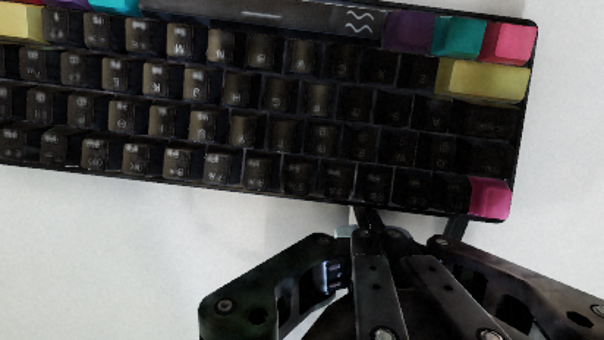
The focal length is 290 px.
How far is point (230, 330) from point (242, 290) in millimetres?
13

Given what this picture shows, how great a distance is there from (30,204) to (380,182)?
0.693 feet

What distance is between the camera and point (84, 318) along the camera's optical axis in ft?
0.655

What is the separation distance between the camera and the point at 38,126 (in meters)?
0.145

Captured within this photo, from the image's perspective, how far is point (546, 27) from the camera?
0.154 meters

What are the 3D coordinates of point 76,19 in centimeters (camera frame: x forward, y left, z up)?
(13.8, 10.5, 7.1)

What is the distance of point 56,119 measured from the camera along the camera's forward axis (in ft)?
0.463

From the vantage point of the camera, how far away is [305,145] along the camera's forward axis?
0.465 feet

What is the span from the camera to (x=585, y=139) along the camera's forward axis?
0.165m

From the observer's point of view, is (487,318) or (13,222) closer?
(487,318)

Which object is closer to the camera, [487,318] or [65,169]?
[487,318]

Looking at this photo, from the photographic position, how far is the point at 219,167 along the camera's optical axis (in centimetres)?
13.8

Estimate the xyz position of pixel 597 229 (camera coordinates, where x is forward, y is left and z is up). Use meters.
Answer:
(0.175, -0.185, -0.037)

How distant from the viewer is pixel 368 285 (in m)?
0.086

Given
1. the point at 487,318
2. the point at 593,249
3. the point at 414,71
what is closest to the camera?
the point at 487,318

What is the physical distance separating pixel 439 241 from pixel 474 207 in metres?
0.038

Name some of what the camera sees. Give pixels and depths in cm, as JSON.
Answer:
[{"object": "black keyboard", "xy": [339, 82], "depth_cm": 14.7}]

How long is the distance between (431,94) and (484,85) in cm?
2.3
